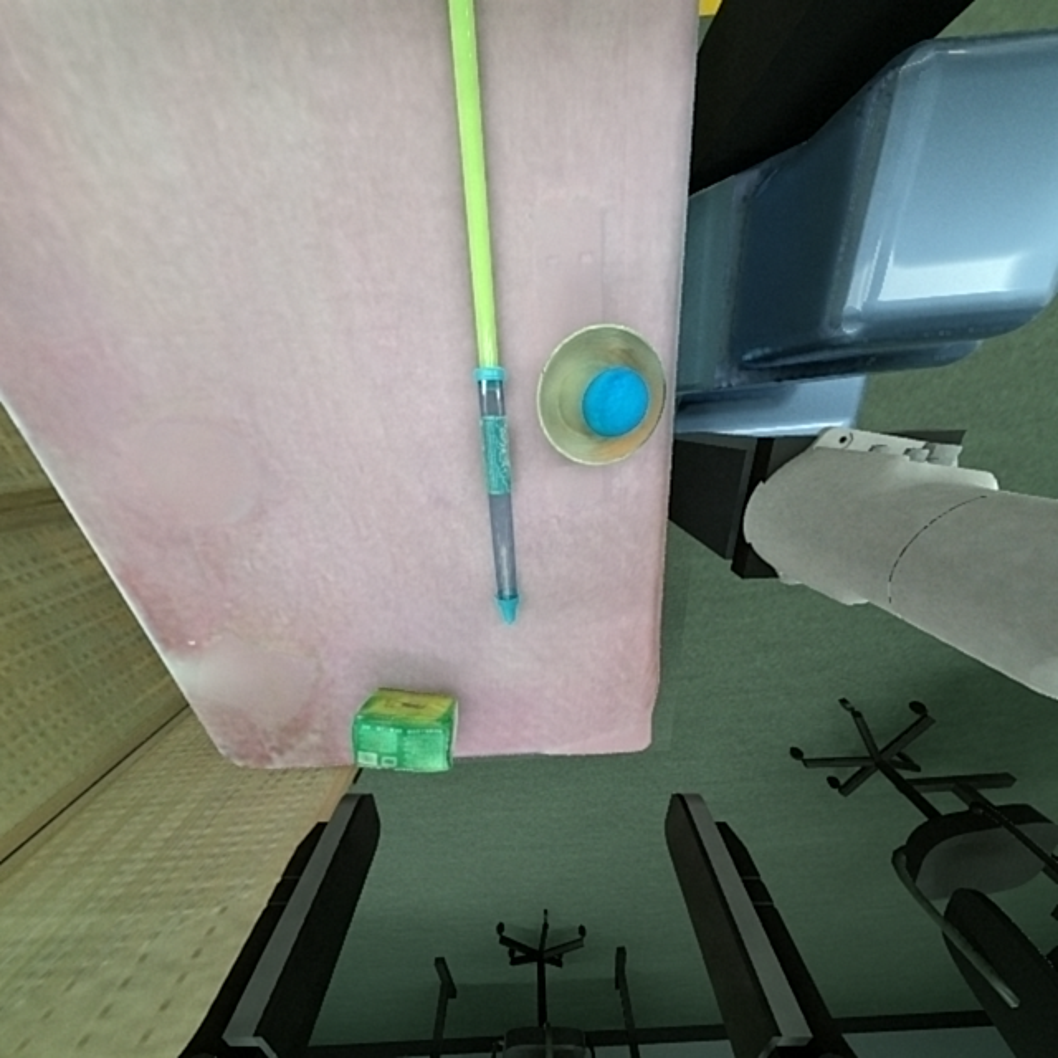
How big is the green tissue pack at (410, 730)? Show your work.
Actual size ≈ 13.5 cm
Edge pixels: (352, 725), (456, 734)
Size in pixels = √((456 - 352)² + (734 - 725)²) = 104 px
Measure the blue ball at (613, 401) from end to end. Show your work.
Actual size ≈ 5.9 cm
Edge pixels: (592, 380), (638, 425)
Size in pixels = √((638 - 592)² + (425 - 380)²) = 64 px
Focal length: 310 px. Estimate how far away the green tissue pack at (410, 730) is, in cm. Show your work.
Distance from the camera = focal length · actual size / size in pixels = 310 · 13.5 / 104 = 40.2 cm
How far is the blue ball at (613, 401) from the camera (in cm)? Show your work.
Distance from the camera = focal length · actual size / size in pixels = 310 · 5.9 / 64 = 28.6 cm
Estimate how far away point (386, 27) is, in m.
0.236
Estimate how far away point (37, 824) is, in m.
0.497
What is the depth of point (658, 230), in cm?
28.0
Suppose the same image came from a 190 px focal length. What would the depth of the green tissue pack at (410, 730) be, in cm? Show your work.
Distance from the camera = focal length · actual size / size in pixels = 190 · 13.5 / 104 = 24.7 cm
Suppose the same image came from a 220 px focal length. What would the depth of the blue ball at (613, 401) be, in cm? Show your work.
Distance from the camera = focal length · actual size / size in pixels = 220 · 5.9 / 64 = 20.3 cm
